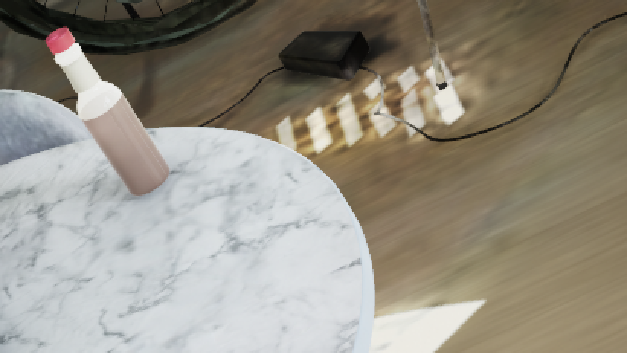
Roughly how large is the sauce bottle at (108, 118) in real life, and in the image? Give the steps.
Physical size ≈ 15.8 cm
Endpoints: (65, 52), (156, 189)
Size in pixels = sqrt((156 - 65)^2 + (189 - 52)^2) = 164 px
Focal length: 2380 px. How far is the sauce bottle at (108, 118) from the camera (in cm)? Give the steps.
Distance from the camera = focal length * physical size / size in pixels = 2380 * 15.8 / 164 = 229.3 cm
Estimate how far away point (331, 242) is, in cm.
194.8
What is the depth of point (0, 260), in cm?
225.7
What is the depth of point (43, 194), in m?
2.329
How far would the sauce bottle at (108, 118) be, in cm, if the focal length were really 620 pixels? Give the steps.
Distance from the camera = focal length * physical size / size in pixels = 620 * 15.8 / 164 = 59.7 cm
